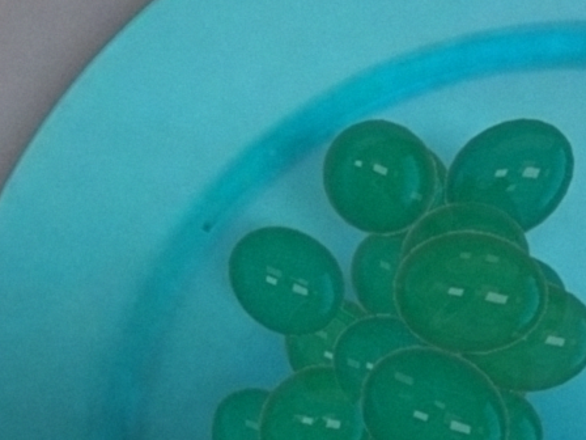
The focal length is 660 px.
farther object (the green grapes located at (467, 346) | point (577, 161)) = Point (577, 161)
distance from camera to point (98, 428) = 13.0 cm
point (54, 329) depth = 12.7 cm
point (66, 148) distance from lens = 12.2 cm
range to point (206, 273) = 13.2 cm
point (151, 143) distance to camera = 12.2 cm
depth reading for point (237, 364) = 13.3 cm
